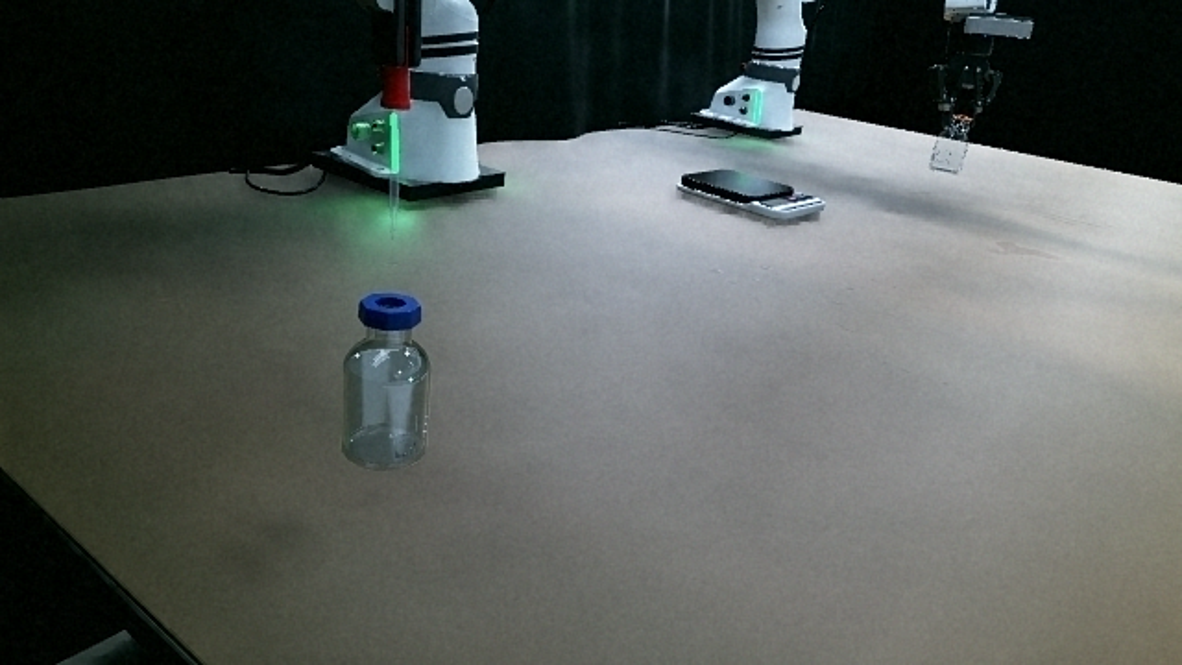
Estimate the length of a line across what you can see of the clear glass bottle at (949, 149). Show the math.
True size ~ 10.4 cm
Endpoints: (944, 173), (958, 114)
Size in pixels = sqrt((958 - 944)**2 + (173 - 114)**2) = 61 px
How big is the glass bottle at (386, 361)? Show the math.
True size ~ 11.0 cm
Endpoints: (386, 294), (386, 471)
Size in pixels = 471 - 294 = 177 px
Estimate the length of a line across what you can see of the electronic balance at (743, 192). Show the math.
True size ~ 21.2 cm
Endpoints: (681, 175), (814, 212)
Size in pixels = sqrt((814 - 681)**2 + (212 - 175)**2) = 138 px
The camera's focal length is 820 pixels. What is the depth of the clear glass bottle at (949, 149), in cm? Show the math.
Distance = focal length * true size / size in pixels = 820 * 10.4 / 61 = 139.8 cm
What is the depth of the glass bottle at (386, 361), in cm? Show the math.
Distance = focal length * true size / size in pixels = 820 * 11.0 / 177 = 51.0 cm
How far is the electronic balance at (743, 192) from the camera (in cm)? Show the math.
Distance = focal length * true size / size in pixels = 820 * 21.2 / 138 = 126.0 cm
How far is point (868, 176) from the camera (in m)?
1.65
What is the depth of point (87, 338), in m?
0.64
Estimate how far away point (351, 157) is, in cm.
113.3
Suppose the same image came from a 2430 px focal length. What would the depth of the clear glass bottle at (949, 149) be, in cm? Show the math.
Distance = focal length * true size / size in pixels = 2430 * 10.4 / 61 = 414.3 cm
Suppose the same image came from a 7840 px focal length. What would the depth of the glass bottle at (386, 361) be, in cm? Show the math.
Distance = focal length * true size / size in pixels = 7840 * 11.0 / 177 = 487.2 cm
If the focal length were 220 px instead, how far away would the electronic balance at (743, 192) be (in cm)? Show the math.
Distance = focal length * true size / size in pixels = 220 * 21.2 / 138 = 33.8 cm
